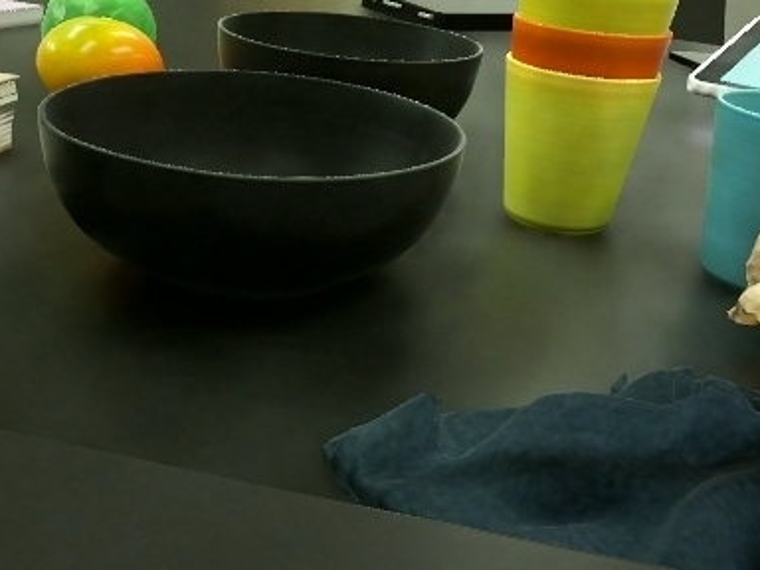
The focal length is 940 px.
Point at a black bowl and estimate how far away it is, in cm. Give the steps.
Pixel: (325, 185)
Endpoints: (47, 168), (446, 201)
Size in the image = sqrt((446 - 47)^2 + (201 - 168)^2) = 400 px
Actual size ≈ 14.7 cm
Distance = focal length * actual size / size in the image = 940 * 14.7 / 400 = 34.5 cm
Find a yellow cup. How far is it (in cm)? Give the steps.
Pixel: (563, 171)
Endpoints: (559, 233), (582, 77)
Size in the image = sqrt((582 - 559)^2 + (233 - 77)^2) = 158 px
Actual size ≈ 8.1 cm
Distance = focal length * actual size / size in the image = 940 * 8.1 / 158 = 48.2 cm
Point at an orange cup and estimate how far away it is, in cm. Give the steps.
Pixel: (616, 54)
Endpoints: (512, 40), (662, 57)
Size in the image = sqrt((662 - 512)^2 + (57 - 40)^2) = 151 px
Actual size ≈ 7.2 cm
Distance = focal length * actual size / size in the image = 940 * 7.2 / 151 = 44.8 cm
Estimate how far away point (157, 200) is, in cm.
31.8
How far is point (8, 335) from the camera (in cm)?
33.5
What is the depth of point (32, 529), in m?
0.133
